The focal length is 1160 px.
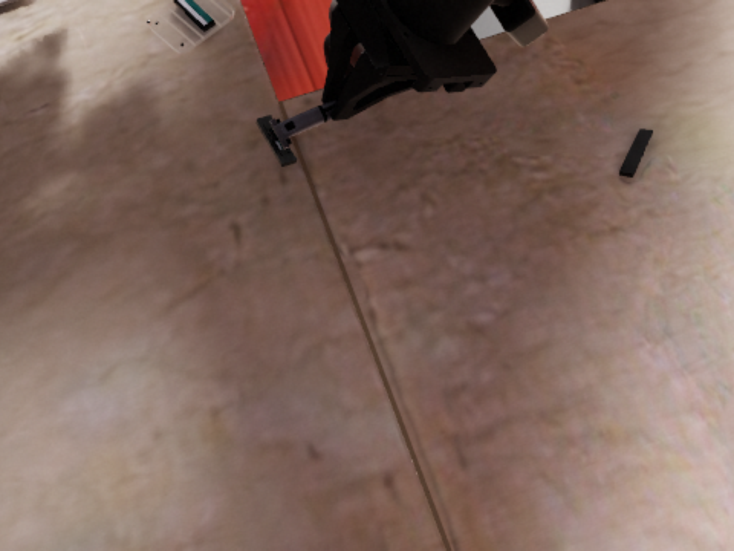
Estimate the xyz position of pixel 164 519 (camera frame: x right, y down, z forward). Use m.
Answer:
(-0.120, 0.145, 0.694)

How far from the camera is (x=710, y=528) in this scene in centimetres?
66.5

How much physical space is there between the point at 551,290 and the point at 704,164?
0.14 m

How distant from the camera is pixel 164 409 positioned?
72.8 cm

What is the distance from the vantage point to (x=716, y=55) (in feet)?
2.71

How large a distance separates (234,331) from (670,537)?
0.30m

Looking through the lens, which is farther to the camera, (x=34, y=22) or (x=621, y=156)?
(x=34, y=22)

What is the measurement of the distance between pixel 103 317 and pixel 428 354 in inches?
8.43

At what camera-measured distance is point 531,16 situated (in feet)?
2.37

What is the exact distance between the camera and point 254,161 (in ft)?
2.66

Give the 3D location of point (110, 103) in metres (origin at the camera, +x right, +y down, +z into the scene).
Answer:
(-0.185, -0.124, 0.846)

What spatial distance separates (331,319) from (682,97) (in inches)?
11.67

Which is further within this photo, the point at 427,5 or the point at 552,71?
the point at 552,71

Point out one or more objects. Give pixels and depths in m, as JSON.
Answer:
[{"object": "small black bar", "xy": [638, 146], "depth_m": 0.789}, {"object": "clear cartridge packet", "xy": [184, 35], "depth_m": 0.866}, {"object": "razor cartridge", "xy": [288, 156], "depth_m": 0.746}]

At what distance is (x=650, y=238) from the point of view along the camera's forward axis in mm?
759

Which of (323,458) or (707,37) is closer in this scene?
(323,458)

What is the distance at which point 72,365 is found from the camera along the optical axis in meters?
0.75

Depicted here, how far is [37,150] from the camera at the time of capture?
0.83 m
